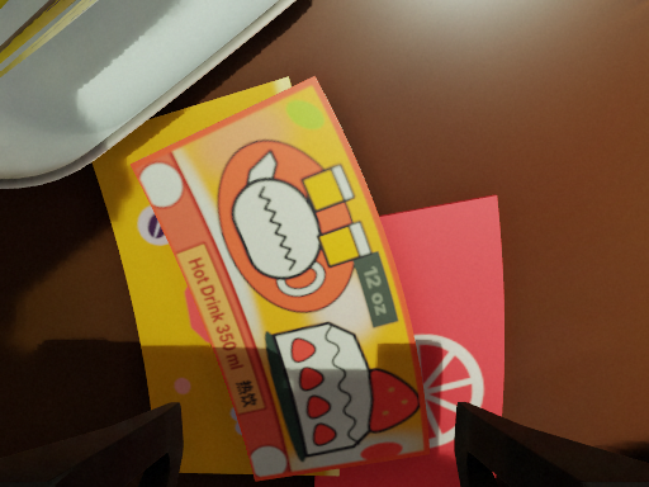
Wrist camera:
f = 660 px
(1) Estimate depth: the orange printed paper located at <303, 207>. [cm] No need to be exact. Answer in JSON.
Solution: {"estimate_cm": 18}
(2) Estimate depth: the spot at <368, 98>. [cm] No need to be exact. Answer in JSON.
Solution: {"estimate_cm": 18}
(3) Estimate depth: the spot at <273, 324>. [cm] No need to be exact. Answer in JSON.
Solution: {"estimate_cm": 19}
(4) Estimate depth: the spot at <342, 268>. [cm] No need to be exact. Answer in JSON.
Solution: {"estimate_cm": 19}
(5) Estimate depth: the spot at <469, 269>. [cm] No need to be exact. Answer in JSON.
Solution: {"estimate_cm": 19}
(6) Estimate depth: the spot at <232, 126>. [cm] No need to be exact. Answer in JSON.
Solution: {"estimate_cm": 18}
